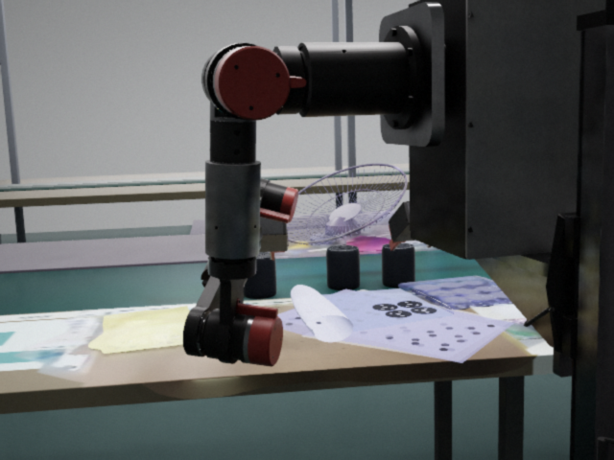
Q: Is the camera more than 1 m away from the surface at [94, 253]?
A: Yes
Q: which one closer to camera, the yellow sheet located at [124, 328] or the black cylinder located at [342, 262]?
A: The yellow sheet
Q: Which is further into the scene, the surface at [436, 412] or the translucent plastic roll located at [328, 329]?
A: The surface at [436, 412]
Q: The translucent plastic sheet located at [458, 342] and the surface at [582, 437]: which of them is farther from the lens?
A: The translucent plastic sheet located at [458, 342]
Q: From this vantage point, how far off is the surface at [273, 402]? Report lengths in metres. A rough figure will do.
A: ~2.9 m
